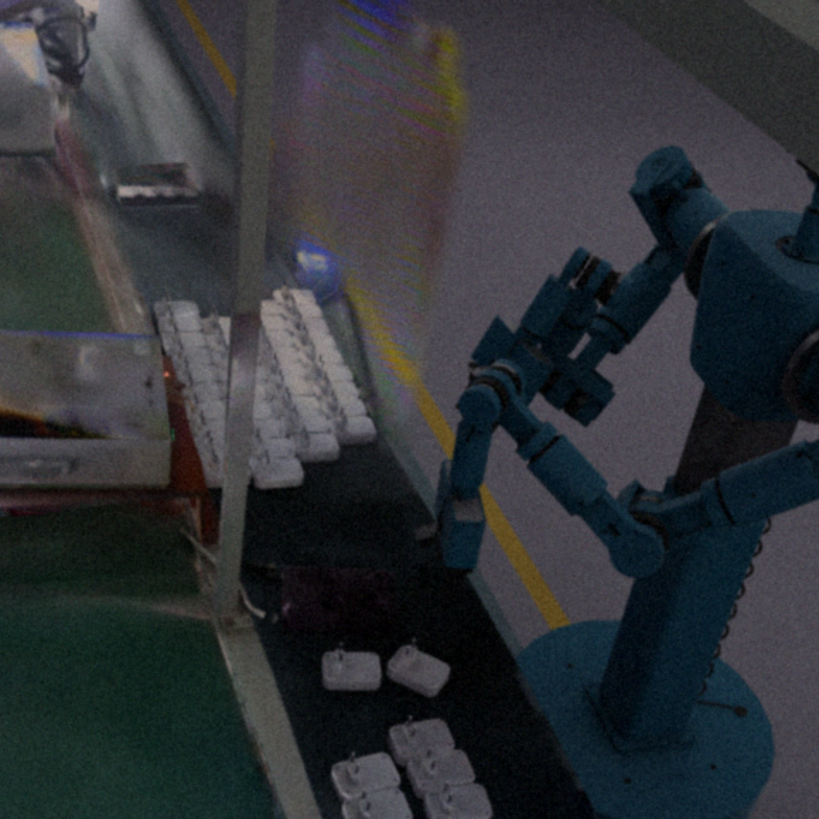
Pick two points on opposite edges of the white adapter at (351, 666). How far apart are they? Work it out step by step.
True size ≈ 8.7 cm
Edges: (321, 666), (380, 666)
Size in the image = 380 - 321 = 59 px
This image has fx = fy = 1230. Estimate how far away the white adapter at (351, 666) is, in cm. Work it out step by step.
Depth = focal length · true size / size in the image = 1230 · 8.7 / 59 = 181.4 cm
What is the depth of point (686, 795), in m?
2.348
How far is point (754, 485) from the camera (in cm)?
164.0
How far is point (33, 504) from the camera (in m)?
1.813
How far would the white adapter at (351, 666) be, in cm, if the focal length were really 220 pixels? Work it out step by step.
Depth = focal length · true size / size in the image = 220 · 8.7 / 59 = 32.4 cm
